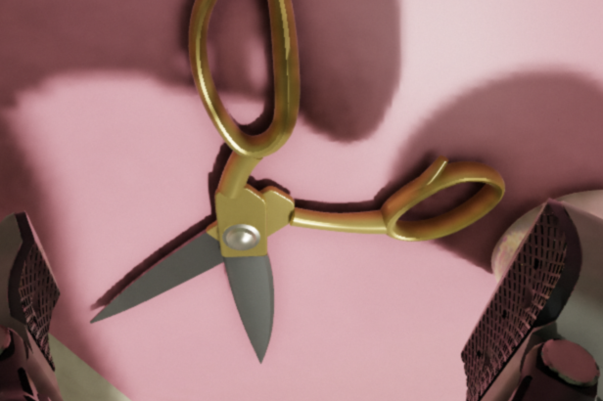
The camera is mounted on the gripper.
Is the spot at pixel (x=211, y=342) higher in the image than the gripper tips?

no

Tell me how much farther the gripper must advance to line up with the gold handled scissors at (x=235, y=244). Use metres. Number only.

0.021

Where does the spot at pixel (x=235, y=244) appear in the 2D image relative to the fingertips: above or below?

below

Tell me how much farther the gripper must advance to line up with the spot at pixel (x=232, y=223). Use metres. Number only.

0.025

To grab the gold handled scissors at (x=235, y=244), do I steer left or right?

left

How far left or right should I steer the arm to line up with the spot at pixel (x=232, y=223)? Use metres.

0.016 to the left

